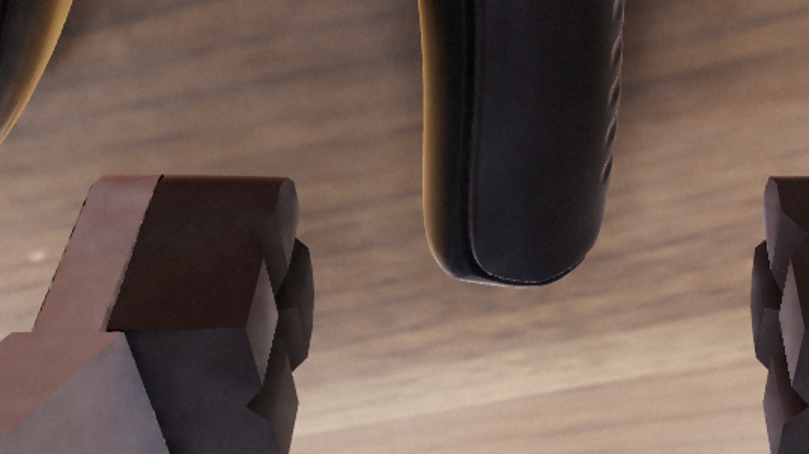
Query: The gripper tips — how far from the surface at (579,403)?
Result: around 9.0 centimetres
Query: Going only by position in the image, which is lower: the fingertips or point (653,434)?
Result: point (653,434)
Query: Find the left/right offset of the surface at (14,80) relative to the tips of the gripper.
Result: left: 4.9 centimetres
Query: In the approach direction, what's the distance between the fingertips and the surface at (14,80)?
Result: around 1.8 centimetres
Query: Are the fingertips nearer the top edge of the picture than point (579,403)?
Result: yes
